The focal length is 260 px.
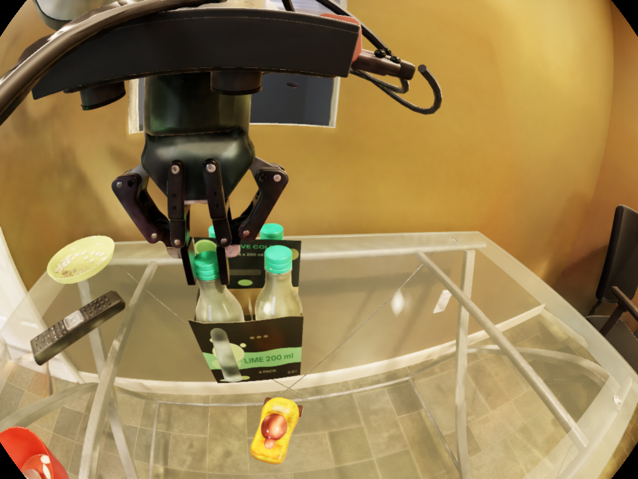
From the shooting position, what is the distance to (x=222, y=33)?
0.204ft

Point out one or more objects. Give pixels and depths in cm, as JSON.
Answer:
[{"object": "yellow dish", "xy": [81, 246], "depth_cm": 46.1}, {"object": "black remote control", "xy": [112, 307], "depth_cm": 30.8}, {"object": "bottle", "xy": [209, 305], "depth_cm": 21.7}, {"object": "small yellow toy", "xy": [281, 414], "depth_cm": 22.4}]

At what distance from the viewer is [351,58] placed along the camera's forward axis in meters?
0.079

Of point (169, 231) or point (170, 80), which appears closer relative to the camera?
point (170, 80)

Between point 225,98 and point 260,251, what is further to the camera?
point 260,251

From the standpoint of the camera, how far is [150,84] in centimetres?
11.1

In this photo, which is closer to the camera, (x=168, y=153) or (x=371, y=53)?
(x=371, y=53)

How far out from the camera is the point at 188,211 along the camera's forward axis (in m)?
0.192

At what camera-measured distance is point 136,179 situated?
14.8cm

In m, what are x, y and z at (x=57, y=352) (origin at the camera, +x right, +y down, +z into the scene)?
(-0.381, 0.164, 0.215)

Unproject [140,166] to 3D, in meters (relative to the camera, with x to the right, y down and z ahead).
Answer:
(-0.129, -0.053, 0.152)

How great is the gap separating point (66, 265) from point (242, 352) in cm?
51.7

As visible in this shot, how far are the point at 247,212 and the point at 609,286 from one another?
1.618 m

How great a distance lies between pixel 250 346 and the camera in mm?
242

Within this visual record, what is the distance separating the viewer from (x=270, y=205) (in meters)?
0.185

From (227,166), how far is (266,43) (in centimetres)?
10.8

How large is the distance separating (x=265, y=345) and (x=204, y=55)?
0.247 meters

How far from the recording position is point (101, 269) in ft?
1.330
